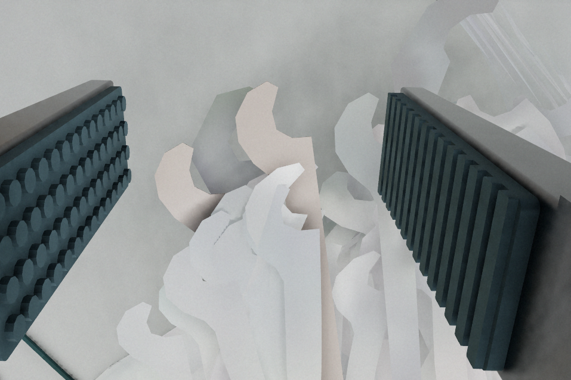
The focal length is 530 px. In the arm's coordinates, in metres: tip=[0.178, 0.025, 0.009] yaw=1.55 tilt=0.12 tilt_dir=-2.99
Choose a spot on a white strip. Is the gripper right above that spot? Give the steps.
White strip: at (169, 185)
Where the gripper would land: (262, 113)
Error right in the image ≈ -0.029 m
Error up in the image ≈ -0.025 m
Image right, in the arm's axes = (cos(yaw), sin(yaw)) = (cos(1.55), sin(1.55)) = (0.021, 1.000)
Image up, in the arm's axes = (-sin(yaw), cos(yaw)) = (-1.000, 0.021)
Move = error right · image right + error up · image up = -0.029 · (0.021, 1.000) + (-0.025) · (-1.000, 0.021) = (0.024, -0.030) m
Goal = tip + move = (0.178, 0.025) + (0.024, -0.030) = (0.202, -0.005) m
Length of the move = √(0.024² + (-0.030)²) = 0.038 m
Lined up (within 0.02 m)? 0.038 ≥ 0.02, so no
